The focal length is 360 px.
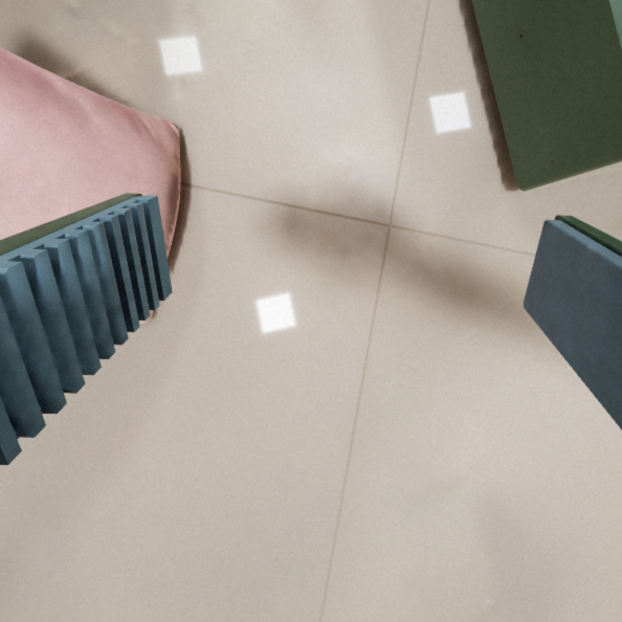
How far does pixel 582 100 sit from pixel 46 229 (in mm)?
440

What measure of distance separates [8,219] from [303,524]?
0.492 meters

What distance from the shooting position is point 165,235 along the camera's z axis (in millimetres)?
440

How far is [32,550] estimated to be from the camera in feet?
1.832

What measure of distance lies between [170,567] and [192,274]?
1.221 feet

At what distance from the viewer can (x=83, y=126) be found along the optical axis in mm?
331

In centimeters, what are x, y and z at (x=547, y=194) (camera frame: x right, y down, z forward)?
(37.5, -18.7, 49.1)

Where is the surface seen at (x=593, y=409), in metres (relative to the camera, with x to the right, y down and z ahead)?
(0.445, 0.144, 0.546)

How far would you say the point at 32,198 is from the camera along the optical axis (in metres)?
0.310

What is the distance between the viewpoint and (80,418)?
21.03 inches

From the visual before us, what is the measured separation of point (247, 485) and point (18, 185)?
0.435 meters

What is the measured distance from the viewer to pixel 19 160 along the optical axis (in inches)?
11.58

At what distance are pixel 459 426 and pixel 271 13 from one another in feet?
2.162

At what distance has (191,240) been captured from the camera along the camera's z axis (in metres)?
0.499

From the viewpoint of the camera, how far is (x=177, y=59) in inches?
18.07

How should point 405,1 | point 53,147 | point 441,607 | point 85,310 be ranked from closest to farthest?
point 85,310 < point 53,147 < point 405,1 < point 441,607

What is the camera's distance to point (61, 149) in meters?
0.316

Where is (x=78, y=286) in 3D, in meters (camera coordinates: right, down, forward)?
(-0.035, -0.006, 0.062)

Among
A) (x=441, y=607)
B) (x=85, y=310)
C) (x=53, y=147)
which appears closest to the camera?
(x=85, y=310)

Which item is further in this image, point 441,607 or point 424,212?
point 441,607

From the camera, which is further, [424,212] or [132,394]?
[132,394]

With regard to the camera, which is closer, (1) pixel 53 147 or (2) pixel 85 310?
(2) pixel 85 310

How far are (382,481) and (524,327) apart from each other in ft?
0.996
